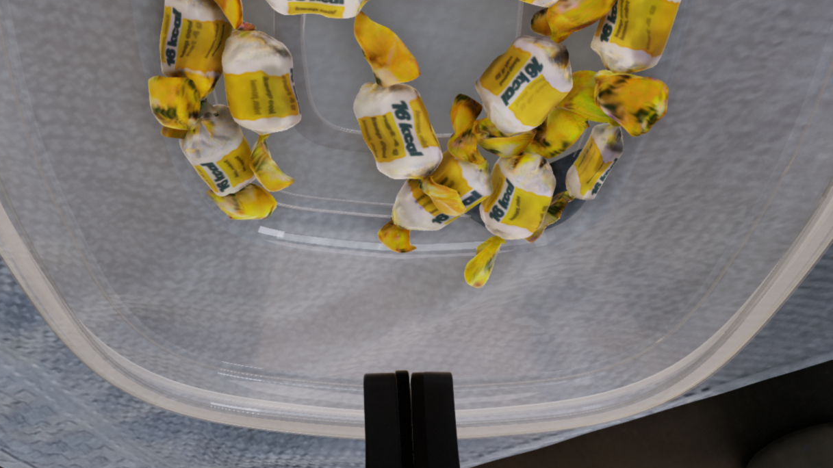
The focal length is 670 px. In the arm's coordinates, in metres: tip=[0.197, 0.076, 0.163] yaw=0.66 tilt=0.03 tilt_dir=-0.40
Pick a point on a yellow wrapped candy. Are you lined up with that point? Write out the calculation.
Yellow wrapped candy: at (507, 96)
Where the gripper would land: (402, 158)
Gap right in the picture ≈ 0.026 m
Gap up in the picture ≈ 0.015 m
Picture right, in the arm's axes = (cos(yaw), sin(yaw)) = (cos(0.66), sin(0.66)) = (0.790, 0.613)
Picture up, in the arm's axes = (-sin(yaw), cos(yaw)) = (-0.613, 0.790)
Move = gap right × picture right + gap up × picture up = 0.026 × (0.790, 0.613) + 0.015 × (-0.613, 0.790) = (0.011, 0.028) m
Target = tip + move = (0.197, 0.076) + (0.011, 0.028) = (0.208, 0.104) m
Distance to move = √(0.011² + 0.028²) = 0.030 m
Lined up (within 0.02 m)? 0.030 ≥ 0.02, so no
